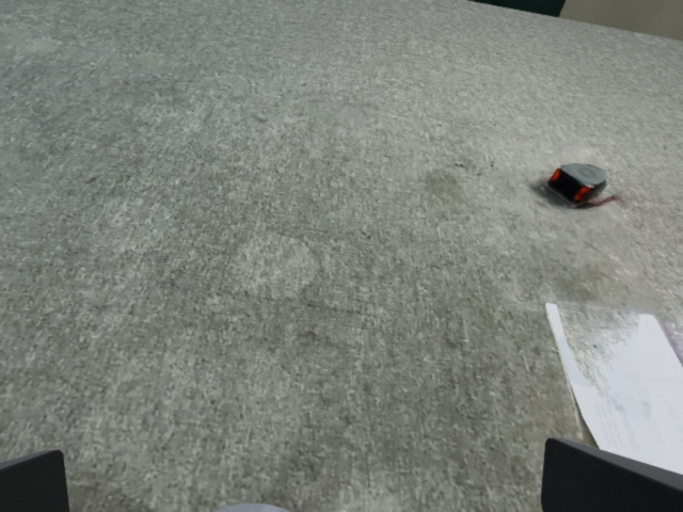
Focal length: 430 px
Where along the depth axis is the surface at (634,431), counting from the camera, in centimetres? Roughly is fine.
Estimated at 39 centimetres.
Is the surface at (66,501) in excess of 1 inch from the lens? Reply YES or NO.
YES
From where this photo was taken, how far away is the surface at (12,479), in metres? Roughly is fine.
Somewhere near 0.07 metres.
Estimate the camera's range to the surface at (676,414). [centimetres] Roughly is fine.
About 41 centimetres from the camera.
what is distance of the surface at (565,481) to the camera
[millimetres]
The depth is 71 millimetres.
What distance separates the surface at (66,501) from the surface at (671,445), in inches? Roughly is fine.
About 19 inches.
